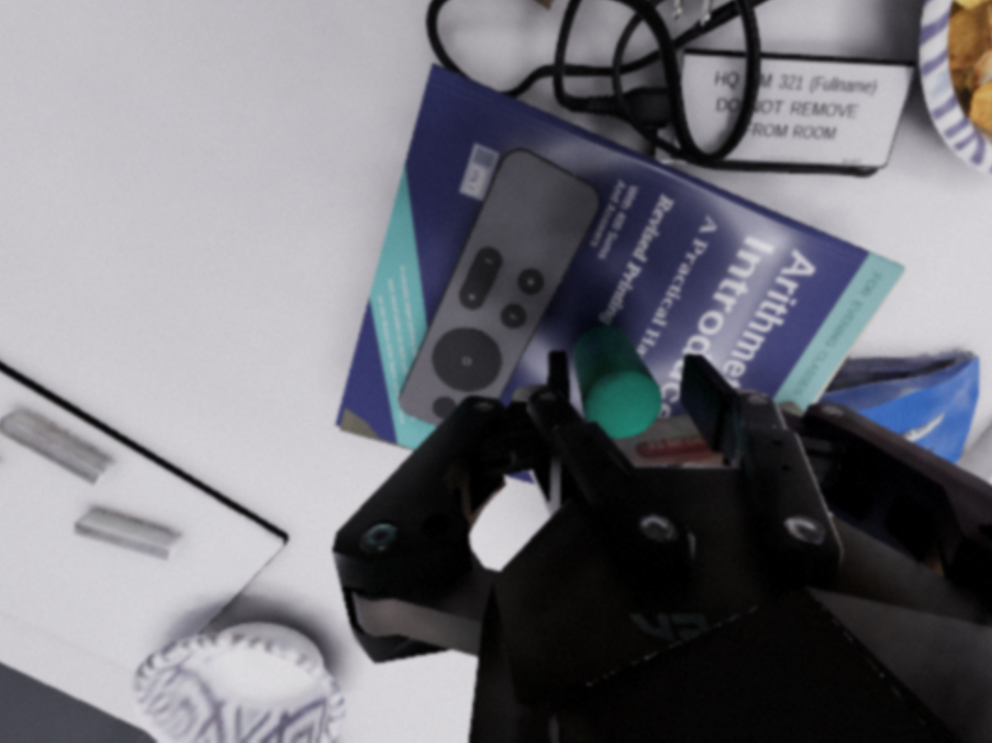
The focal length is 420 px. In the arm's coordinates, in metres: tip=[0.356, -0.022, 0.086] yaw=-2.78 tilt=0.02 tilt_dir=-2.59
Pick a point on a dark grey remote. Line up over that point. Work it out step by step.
Dark grey remote: pixel (542, 213)
Going straight down, the gripper lands at: (606, 337)
Gap right in the picture ≈ -0.032 m
Gap up in the picture ≈ 0.060 m
Picture right, in the arm's axes = (cos(yaw), sin(yaw)) = (cos(-2.78), sin(-2.78)) = (-0.935, -0.354)
Picture up, in the arm's axes = (-sin(yaw), cos(yaw)) = (0.354, -0.935)
Move = gap right × picture right + gap up × picture up = -0.032 × (-0.935, -0.354) + 0.060 × (0.354, -0.935) = (0.051, -0.045) m
Goal = tip + move = (0.356, -0.022) + (0.051, -0.045) = (0.407, -0.067) m
Distance to move = √(0.051² + (-0.045)²) = 0.068 m
Lined up to begin with (within 0.02 m)? 0.068 ≥ 0.02, so no
